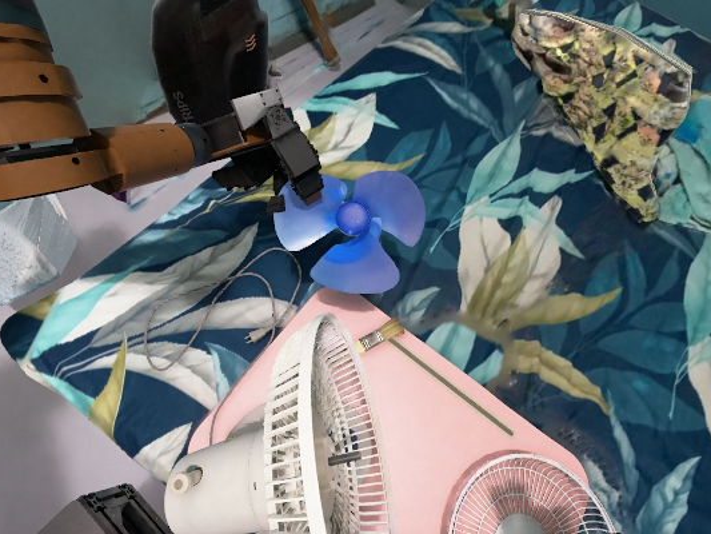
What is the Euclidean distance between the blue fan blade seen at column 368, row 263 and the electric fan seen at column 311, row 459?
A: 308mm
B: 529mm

A: 308mm

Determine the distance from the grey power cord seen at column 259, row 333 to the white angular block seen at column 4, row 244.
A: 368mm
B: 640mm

B: 640mm

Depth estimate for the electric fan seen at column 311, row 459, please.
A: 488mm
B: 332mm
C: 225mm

C: 225mm

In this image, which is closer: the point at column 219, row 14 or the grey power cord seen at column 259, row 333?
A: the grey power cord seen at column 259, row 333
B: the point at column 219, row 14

A: the grey power cord seen at column 259, row 333

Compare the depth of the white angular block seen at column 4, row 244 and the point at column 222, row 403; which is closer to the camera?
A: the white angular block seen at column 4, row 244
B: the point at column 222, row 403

B: the point at column 222, row 403

